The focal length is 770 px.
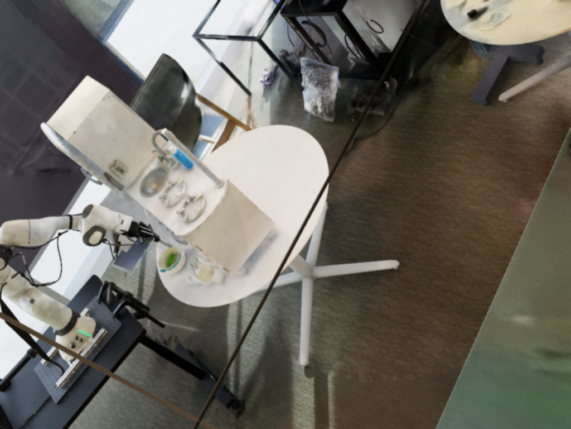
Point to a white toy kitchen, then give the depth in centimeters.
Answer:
(126,138), 338.0 centimeters

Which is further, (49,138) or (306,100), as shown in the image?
(306,100)

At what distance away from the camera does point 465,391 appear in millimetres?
2822

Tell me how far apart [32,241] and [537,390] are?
6.676 feet

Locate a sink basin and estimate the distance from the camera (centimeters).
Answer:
(150, 189), 344.7 centimeters

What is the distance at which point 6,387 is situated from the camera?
3.780 metres

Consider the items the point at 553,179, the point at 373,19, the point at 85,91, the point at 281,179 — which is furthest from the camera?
the point at 373,19

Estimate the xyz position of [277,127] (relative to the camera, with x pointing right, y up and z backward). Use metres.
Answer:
(-0.037, 0.435, -3.859)

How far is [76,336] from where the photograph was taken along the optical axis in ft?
11.598

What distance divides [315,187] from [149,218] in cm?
75.2

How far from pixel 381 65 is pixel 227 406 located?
209.2 cm

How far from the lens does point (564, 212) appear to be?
2.997 m

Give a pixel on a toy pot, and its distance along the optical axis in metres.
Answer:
(175,267), 3.668 metres

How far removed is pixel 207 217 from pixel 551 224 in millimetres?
1338

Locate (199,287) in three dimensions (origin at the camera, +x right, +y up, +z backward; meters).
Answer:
(-0.393, -0.334, -3.555)

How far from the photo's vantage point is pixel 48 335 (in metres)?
3.828

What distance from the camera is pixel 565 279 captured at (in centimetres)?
287.1

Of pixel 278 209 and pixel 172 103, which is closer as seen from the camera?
pixel 278 209

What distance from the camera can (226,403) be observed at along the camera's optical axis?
3.957 m

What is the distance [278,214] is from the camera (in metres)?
3.517
